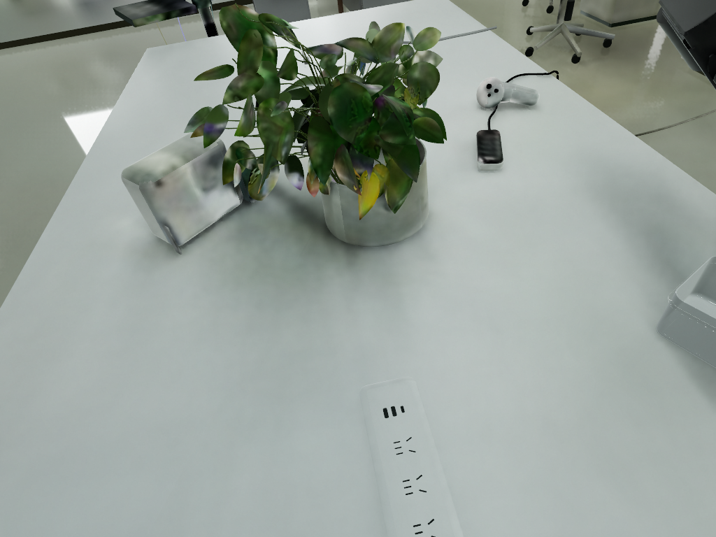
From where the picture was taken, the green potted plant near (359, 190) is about 56.6 cm away.
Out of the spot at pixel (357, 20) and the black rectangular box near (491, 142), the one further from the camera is the spot at pixel (357, 20).
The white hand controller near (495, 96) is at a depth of 99.5 cm.
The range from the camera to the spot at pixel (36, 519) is 47.4 cm.
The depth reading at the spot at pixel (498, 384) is 52.4 cm.
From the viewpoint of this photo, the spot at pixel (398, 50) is 62.8 cm away.
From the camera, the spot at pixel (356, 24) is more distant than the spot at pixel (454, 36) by 23.1 cm.
